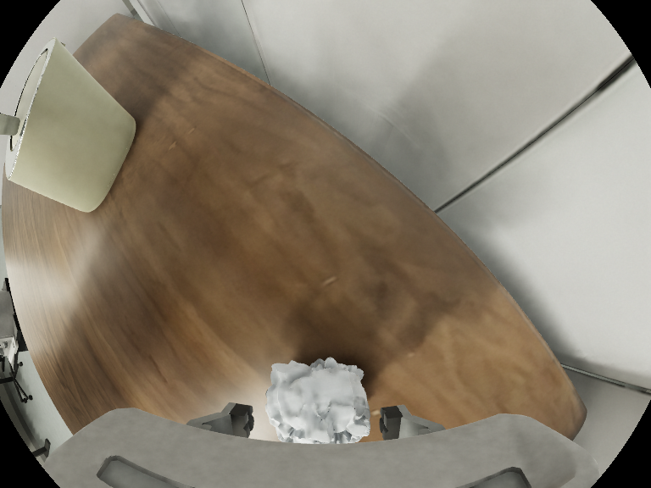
Input: distance from camera to the cream colored bin at (74,158) (cm)? No need to be exact. Format: JSON
Output: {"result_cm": 14}
Input: Report the depth value at the crumpled paper at (317,413). (Unit: cm) No need to be exact. Format: JSON
Output: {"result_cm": 11}
Input: How far is point (147,417) from me, looking through this camera (cm)? No need to be exact. Format: JSON
Output: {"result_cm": 7}
